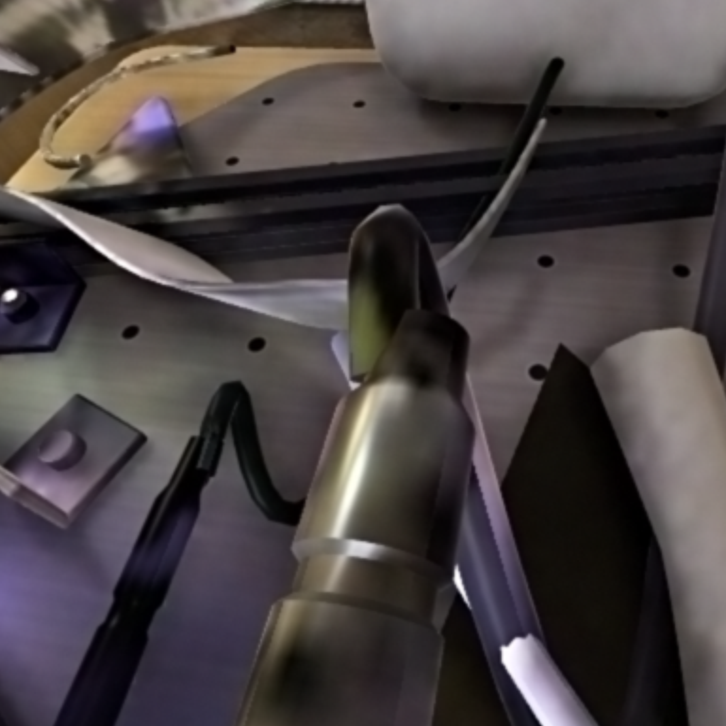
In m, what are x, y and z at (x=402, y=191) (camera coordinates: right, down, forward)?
(0.012, -0.050, 0.168)

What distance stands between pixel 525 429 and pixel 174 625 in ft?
0.285

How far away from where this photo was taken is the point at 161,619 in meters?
0.141

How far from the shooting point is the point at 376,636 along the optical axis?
0.051m

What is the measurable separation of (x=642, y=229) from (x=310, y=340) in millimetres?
108

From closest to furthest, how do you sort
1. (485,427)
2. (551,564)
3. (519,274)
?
(551,564)
(485,427)
(519,274)

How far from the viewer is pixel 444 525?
0.188ft

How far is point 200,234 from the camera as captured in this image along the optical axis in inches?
7.40

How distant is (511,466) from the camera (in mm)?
141

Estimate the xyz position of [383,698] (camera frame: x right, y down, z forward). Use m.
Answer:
(0.002, 0.025, 0.049)

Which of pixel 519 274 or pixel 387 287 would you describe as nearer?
pixel 387 287

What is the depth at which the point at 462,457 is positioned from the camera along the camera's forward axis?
62mm

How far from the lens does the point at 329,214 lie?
17.2 centimetres

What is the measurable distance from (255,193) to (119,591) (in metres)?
0.117

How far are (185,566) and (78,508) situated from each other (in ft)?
0.102

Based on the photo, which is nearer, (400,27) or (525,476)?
(525,476)

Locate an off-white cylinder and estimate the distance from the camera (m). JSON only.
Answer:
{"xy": [681, 478], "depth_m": 0.110}

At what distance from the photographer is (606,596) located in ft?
0.404
